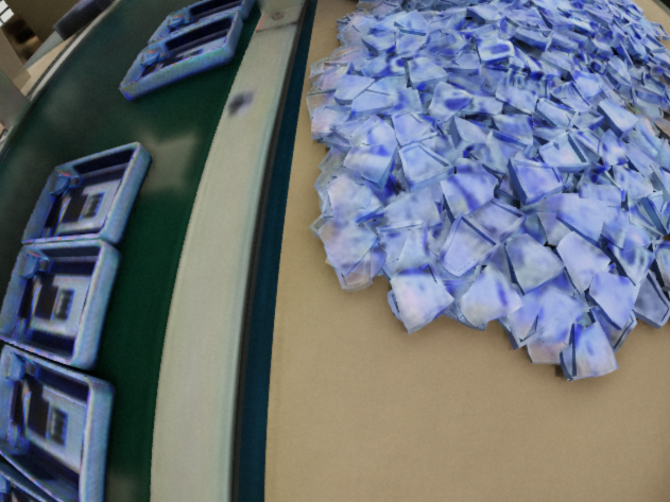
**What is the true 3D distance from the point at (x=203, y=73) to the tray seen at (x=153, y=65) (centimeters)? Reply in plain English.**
The point at (x=203, y=73) and the tray seen at (x=153, y=65) sit about 8.9 centimeters from each other.

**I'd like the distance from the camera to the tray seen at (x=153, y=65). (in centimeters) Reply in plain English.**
The depth at the tray seen at (x=153, y=65) is 28.7 centimeters.

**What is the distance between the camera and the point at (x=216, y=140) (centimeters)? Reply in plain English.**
The distance between the camera and the point at (x=216, y=140) comes out to 19.2 centimeters.

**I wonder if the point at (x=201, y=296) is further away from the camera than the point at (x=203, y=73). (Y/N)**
N

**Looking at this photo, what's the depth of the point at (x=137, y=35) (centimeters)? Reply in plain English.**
The z-distance from the camera to the point at (x=137, y=35) is 36.2 centimeters.

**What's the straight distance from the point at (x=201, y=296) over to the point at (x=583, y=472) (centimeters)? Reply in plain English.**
The 3D distance between the point at (x=201, y=296) and the point at (x=583, y=472) comes to 17.2 centimeters.

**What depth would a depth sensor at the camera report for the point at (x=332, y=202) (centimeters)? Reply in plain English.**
The range from the camera to the point at (x=332, y=202) is 14.2 centimeters.

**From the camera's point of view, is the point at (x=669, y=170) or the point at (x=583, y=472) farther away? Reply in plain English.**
Of the point at (x=583, y=472) and the point at (x=669, y=170), the more remote from the camera is the point at (x=669, y=170).

